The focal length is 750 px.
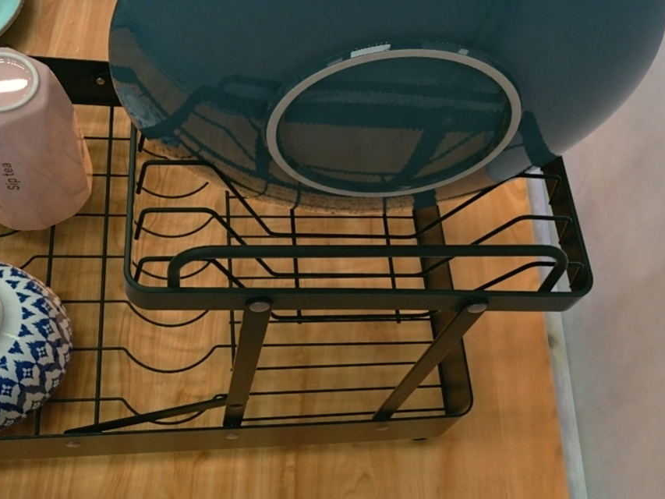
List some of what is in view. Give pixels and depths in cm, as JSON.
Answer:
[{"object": "black dish rack", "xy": [450, 314], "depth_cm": 52.6}]

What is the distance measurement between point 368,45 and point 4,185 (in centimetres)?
33.3

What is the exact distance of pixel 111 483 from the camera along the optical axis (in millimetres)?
491

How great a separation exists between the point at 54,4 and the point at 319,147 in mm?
484

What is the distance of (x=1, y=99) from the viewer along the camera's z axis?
45.6cm

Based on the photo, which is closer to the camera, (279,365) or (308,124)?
(308,124)

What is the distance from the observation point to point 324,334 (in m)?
0.57

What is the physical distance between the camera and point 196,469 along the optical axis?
1.654ft

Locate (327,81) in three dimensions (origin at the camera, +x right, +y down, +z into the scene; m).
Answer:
(-0.002, -0.058, 0.260)

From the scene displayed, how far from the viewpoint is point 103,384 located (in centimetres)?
52.0

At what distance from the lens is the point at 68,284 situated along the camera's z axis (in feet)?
1.81

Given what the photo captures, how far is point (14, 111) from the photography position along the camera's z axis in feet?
1.48

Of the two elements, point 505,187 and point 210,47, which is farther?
point 505,187

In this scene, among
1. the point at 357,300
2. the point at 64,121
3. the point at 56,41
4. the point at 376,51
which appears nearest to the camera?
the point at 376,51

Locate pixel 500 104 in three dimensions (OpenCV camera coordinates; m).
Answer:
(0.063, -0.054, 0.279)

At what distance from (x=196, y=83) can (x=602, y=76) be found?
0.491 ft

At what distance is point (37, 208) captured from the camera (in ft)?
1.69

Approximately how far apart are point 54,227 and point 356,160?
0.32 m
